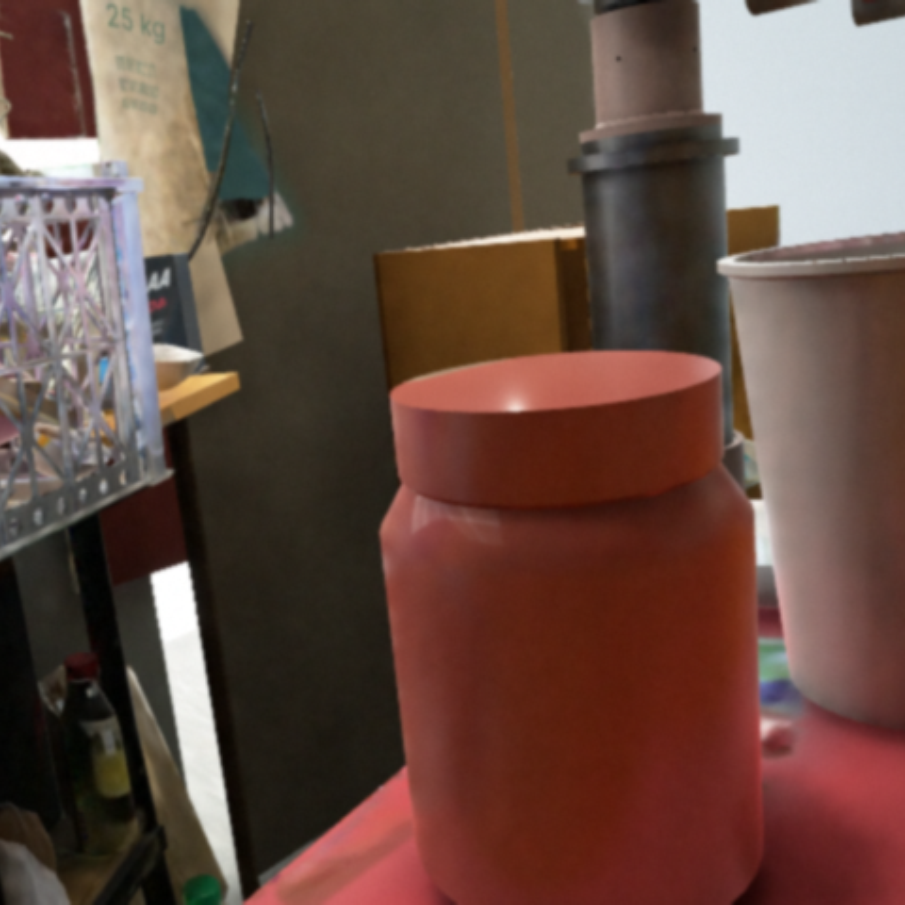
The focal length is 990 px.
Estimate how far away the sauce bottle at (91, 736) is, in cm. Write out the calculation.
Real size ~ 19.3 cm
Endpoints: (79, 652), (109, 855)
Size in the image = sqrt((109 - 79)**2 + (855 - 652)**2) = 205 px
Depth = focal length * real size / size in the image = 990 * 19.3 / 205 = 93.2 cm
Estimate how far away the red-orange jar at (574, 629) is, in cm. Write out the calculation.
Real size ~ 5.3 cm
Endpoints: (392, 634), (757, 625)
Size in the image = sqrt((757 - 392)**2 + (634 - 625)**2) = 365 px
Depth = focal length * real size / size in the image = 990 * 5.3 / 365 = 14.4 cm
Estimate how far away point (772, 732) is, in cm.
20.1
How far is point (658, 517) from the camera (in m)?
0.134
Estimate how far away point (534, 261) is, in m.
1.385
